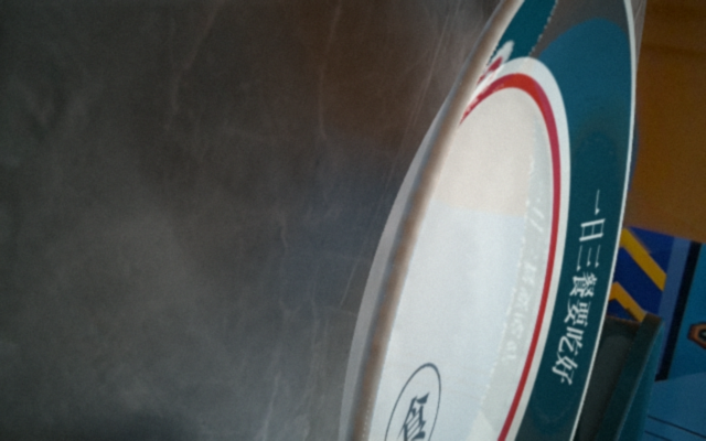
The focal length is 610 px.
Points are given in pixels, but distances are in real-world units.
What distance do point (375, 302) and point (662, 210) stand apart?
65.5 cm

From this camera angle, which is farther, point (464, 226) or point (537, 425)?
point (537, 425)

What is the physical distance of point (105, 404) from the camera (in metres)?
0.15

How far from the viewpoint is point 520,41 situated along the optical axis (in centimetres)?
12.5

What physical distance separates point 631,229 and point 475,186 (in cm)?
61.3

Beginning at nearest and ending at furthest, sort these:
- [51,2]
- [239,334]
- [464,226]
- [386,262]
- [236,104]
[386,262], [51,2], [464,226], [236,104], [239,334]

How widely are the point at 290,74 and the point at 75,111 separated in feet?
0.21

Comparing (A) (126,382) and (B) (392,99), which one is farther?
(B) (392,99)

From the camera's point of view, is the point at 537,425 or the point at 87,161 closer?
the point at 87,161

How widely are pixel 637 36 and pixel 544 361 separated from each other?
38.6 cm

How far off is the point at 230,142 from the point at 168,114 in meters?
0.02

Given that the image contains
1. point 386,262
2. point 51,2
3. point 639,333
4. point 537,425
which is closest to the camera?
point 386,262

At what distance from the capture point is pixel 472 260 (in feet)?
0.48

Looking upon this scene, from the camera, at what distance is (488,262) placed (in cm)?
15.5

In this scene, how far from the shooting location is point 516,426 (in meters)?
0.20

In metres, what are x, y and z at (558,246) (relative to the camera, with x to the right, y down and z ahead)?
(0.069, 0.009, 0.207)

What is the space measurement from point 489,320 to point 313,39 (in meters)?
0.09

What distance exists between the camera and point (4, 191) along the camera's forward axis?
0.12m

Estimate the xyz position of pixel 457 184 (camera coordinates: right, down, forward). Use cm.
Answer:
(2.2, -0.7, 12.8)

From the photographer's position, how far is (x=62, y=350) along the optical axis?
5.30 inches

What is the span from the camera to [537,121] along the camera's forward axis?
0.17 meters

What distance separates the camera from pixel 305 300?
207 mm

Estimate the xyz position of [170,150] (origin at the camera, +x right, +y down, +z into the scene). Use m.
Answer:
(-0.043, -0.017, 0.145)
